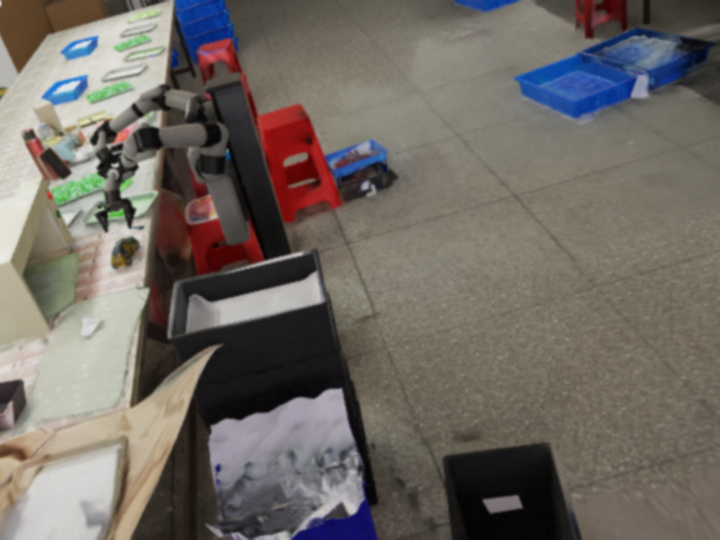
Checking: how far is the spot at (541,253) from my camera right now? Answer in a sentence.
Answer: From the look of it, the spot at (541,253) is 3.46 m from the camera.
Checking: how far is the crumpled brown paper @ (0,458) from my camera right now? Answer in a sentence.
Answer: From the look of it, the crumpled brown paper @ (0,458) is 1.82 m from the camera.
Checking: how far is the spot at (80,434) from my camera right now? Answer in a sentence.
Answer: From the look of it, the spot at (80,434) is 1.88 m from the camera.
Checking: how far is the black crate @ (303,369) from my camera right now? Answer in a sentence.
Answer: From the look of it, the black crate @ (303,369) is 2.11 m from the camera.
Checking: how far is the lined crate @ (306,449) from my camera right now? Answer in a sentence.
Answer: From the look of it, the lined crate @ (306,449) is 1.88 m from the camera.
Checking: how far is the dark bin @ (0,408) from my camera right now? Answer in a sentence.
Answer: From the look of it, the dark bin @ (0,408) is 2.06 m from the camera.
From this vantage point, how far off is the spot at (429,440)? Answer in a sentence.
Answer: From where the picture was taken, the spot at (429,440) is about 2.62 m away.
